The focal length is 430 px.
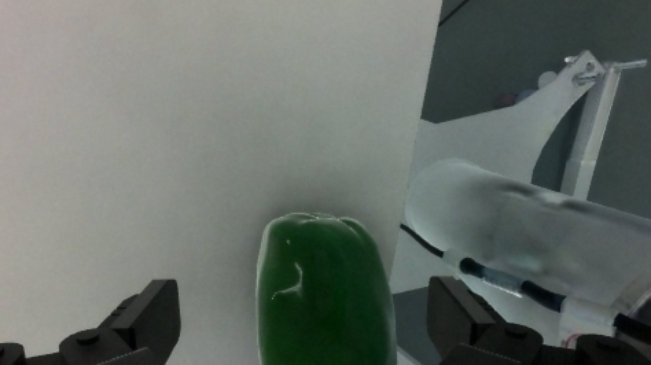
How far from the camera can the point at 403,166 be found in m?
0.246

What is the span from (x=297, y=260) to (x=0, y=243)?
0.180 metres

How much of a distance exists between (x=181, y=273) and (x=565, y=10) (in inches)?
40.61

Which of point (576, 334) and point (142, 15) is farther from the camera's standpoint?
point (576, 334)

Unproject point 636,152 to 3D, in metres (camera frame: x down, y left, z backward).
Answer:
(-0.064, -0.726, -1.035)

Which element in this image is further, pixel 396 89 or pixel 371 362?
pixel 396 89

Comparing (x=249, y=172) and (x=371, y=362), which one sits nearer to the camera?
(x=371, y=362)

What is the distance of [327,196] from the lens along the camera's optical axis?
246mm

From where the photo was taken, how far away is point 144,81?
0.231m

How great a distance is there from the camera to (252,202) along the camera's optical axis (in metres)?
0.244

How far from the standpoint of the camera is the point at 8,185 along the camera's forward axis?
0.235 m

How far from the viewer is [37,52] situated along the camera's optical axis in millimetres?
226

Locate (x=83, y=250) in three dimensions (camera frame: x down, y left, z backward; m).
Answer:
(0.040, 0.140, -0.243)

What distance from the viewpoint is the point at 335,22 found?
23.2cm

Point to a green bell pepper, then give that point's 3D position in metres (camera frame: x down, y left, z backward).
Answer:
[301, 330], at (0.066, 0.011, -0.186)

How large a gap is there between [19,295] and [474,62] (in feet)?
3.125

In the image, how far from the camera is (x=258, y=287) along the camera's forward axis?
7.97 inches
